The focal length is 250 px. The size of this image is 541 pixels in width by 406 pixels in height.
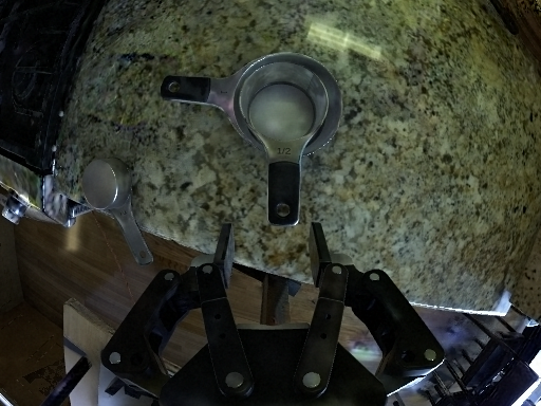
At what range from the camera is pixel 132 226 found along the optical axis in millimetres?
244

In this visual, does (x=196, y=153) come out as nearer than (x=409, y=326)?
No

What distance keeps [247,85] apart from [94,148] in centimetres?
19.4

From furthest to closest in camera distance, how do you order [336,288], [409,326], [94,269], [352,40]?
[94,269] → [352,40] → [336,288] → [409,326]

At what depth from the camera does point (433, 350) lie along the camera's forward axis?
7.0 cm

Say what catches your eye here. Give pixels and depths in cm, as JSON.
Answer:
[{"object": "stove knob", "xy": [13, 210], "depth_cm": 22.8}, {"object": "black stove", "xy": [77, 31], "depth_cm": 18.5}, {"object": "small silver measuring cup", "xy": [110, 184], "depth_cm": 21.1}]

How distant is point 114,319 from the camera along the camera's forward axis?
133.8 centimetres

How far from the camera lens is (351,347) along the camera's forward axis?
1328 mm

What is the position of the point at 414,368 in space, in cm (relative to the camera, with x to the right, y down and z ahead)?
(5.3, 6.1, 6.6)

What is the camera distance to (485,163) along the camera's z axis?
225 mm

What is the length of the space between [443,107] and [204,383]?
1.032 feet

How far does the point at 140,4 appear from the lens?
0.650 ft

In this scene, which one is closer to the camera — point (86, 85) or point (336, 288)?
point (336, 288)

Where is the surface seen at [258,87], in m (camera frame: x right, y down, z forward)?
(-0.011, -0.107, 0.209)

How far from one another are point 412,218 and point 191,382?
0.256 metres

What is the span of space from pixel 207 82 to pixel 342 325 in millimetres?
1467

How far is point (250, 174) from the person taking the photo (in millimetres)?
235

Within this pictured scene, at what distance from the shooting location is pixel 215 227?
0.245 metres
